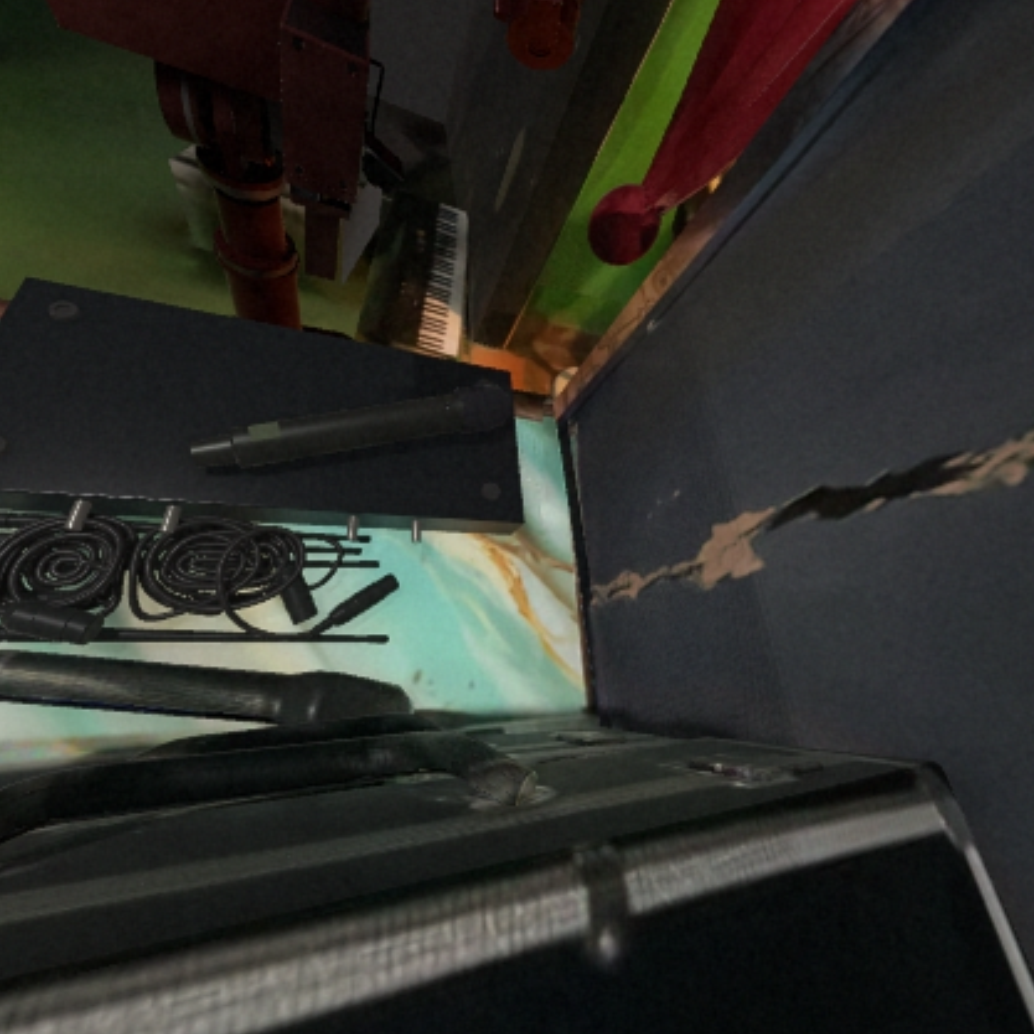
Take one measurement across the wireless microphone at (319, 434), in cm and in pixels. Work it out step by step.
Actual size ≈ 30.6 cm
Edges: (192, 456), (510, 403)
Size in pixels = √((510 − 192)² + (456 − 403)²) = 322 px
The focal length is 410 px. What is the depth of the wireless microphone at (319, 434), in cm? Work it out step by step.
Distance = focal length × actual size / size in pixels = 410 × 30.6 / 322 = 39.0 cm
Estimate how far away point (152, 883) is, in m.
0.126
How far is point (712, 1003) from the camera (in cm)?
12.5
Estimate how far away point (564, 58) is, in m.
0.532
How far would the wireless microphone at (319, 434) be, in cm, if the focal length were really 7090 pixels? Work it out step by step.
Distance = focal length × actual size / size in pixels = 7090 × 30.6 / 322 = 673.8 cm
